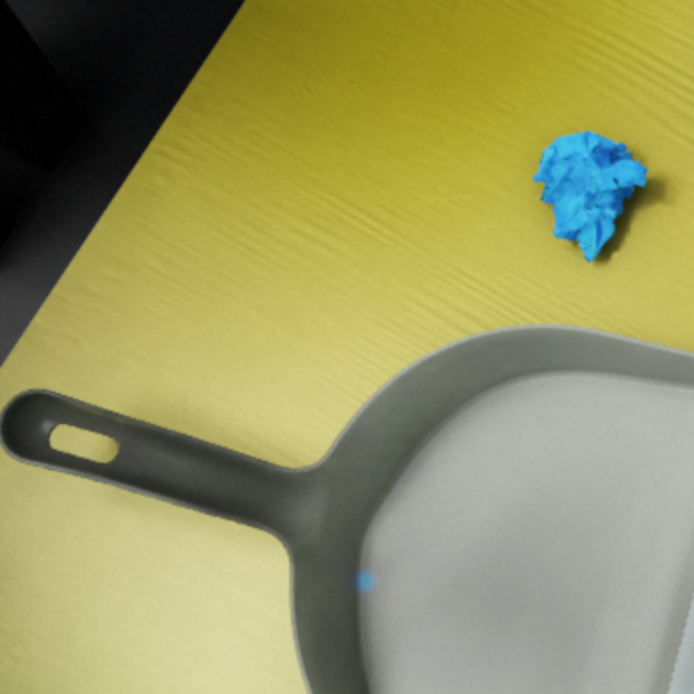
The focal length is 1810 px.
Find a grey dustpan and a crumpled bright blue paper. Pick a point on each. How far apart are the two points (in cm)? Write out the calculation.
Grey dustpan: at (455, 534), depth ~ 74.3 cm
Crumpled bright blue paper: at (585, 209), depth ~ 75.2 cm
Difference in the image plane ~ 14.5 cm
Depth difference = 75.2 - 74.3 = 0.9 cm
Total distance = sqrt(difference in the image plane**2 + depth difference**2) = sqrt(14.5**2 + 0.9**2) = 14.5 cm
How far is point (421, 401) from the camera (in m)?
0.727
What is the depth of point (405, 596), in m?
0.738
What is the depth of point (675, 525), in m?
0.740
